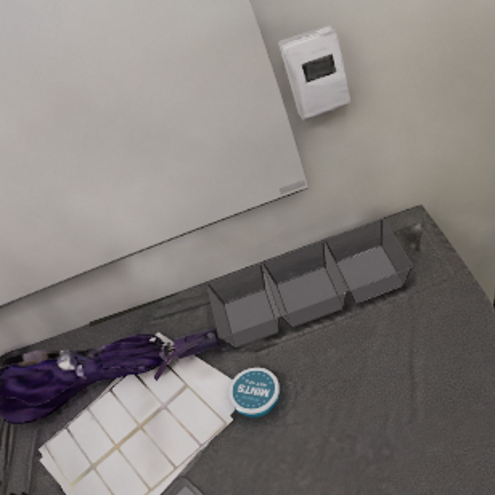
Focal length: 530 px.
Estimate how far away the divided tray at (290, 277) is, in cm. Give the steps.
True size ~ 33.3 cm
Edge pixels: (213, 318), (401, 248)
Size in pixels = sqrt((401 - 213)**2 + (318 - 248)**2) = 201 px
Distance = focal length * true size / size in pixels = 530 * 33.3 / 201 = 87.8 cm
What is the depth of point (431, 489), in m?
0.591
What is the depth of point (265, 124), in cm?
75.1
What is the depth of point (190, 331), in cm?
91.2
